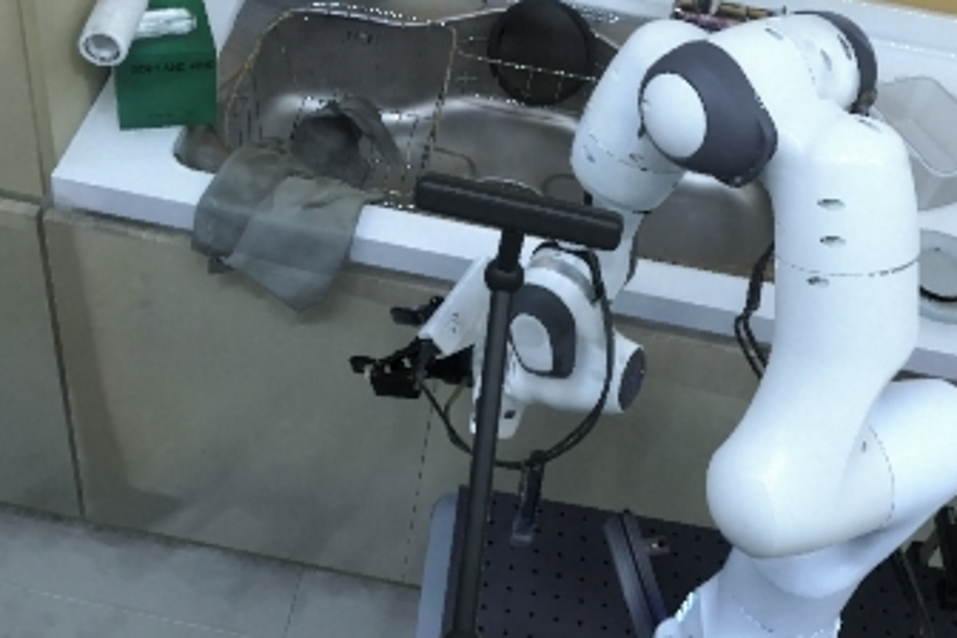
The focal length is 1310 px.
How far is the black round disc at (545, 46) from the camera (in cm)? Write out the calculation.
Real span ≈ 15.7 cm
Edge pixels: (504, 88), (578, 14)
Apparent span = √((578 − 504)² + (88 − 14)²) = 105 px
Depth = focal length × real span / apparent span = 1310 × 15.7 / 105 = 195.9 cm
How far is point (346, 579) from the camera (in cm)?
217.6
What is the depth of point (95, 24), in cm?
151.3
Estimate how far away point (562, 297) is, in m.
1.323
